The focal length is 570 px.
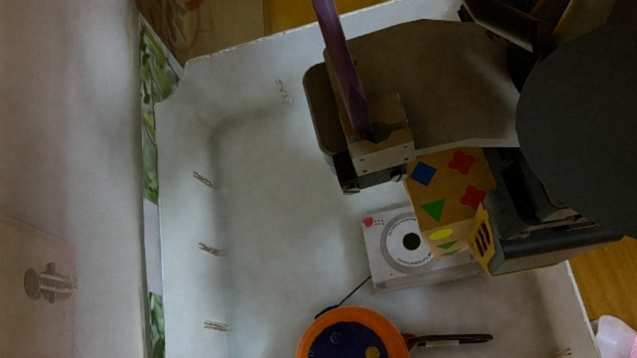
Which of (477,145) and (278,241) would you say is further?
(278,241)

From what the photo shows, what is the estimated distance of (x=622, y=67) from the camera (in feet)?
0.32

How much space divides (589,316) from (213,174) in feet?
1.02

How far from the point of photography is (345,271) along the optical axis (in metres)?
0.44

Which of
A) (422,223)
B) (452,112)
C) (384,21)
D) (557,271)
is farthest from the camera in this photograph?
(384,21)

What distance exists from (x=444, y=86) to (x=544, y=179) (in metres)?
0.08

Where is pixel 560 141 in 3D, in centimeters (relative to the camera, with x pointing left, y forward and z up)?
(-5.0, 11.8, 0.8)

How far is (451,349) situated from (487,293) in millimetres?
47

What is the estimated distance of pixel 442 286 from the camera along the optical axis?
16.48 inches

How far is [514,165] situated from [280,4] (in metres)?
0.39

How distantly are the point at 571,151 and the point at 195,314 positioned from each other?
1.099 feet

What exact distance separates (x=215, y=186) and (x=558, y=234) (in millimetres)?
318

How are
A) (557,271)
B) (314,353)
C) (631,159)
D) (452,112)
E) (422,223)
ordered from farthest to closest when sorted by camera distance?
(314,353) > (557,271) > (422,223) > (452,112) > (631,159)

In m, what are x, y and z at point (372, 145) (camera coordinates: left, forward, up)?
(-0.016, 0.173, 0.010)

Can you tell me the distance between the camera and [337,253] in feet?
1.47

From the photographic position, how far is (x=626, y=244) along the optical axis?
40.0 cm

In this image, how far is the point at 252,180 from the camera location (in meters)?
0.49

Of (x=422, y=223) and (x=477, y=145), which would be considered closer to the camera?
(x=477, y=145)

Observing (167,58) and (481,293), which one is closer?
(481,293)

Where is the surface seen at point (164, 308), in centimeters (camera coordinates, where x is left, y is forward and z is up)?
(9.9, 36.8, -8.4)

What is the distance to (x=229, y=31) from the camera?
0.55 metres

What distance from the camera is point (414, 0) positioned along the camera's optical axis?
40.9 centimetres

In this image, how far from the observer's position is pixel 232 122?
20.08 inches
